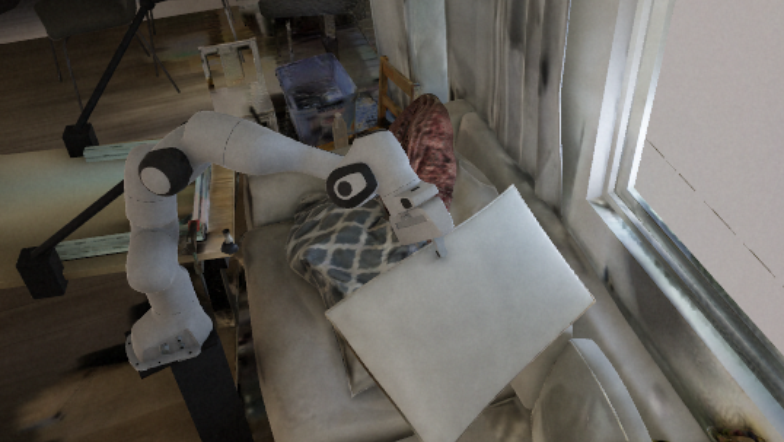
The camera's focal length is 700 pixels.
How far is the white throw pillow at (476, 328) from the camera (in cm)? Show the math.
Actual size ≈ 32.6 cm
Edge pixels: (418, 249), (513, 379)
Size in the image = √((513 − 418)² + (379 − 249)²) = 161 px
Depth = focal length × actual size / size in the image = 700 × 32.6 / 161 = 141.7 cm
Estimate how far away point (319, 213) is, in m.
2.41
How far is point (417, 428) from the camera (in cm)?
130.9
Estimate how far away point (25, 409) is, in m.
2.43
